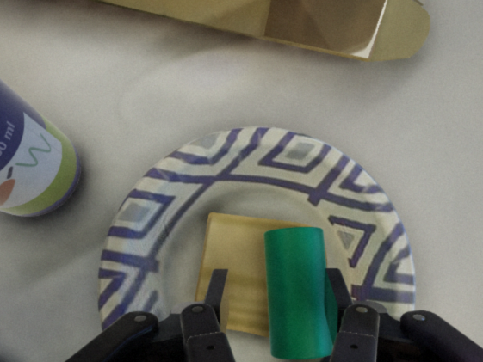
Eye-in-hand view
In the gripper's forward direction, the gap from the tips to the spot at pixel <20, 16> measures 9 cm.
Viewed through the wrist-mounted camera, the spot at pixel <20, 16> is displaced vertically from the gripper's boresight by 13 cm up.
To grasp the spot at pixel <20, 16>, the jaws have to slide left.
